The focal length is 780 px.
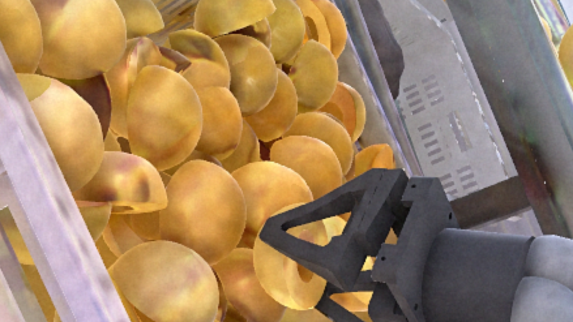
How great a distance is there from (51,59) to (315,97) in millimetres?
289

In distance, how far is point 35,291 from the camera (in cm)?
38.4

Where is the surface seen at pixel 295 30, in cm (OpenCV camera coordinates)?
(0.8, -10.8, 65.4)

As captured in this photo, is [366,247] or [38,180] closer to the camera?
[38,180]

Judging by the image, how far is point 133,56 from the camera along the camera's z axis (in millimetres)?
447

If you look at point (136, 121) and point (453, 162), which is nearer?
point (136, 121)

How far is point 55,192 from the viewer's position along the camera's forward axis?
0.322 metres

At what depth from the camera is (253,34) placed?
1.924ft

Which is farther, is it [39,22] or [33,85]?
[39,22]

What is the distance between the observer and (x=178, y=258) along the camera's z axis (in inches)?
16.21

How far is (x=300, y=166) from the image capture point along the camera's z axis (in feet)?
1.834

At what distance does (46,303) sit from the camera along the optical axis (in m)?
0.387

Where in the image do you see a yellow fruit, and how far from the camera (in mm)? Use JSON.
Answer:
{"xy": [172, 132], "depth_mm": 442}

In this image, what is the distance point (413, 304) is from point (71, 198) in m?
0.169

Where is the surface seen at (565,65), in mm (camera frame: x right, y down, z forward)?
(265, -90, 744)

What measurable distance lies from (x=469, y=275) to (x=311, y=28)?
0.445 meters

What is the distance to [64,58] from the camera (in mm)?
412

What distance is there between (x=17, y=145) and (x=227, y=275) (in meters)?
0.186
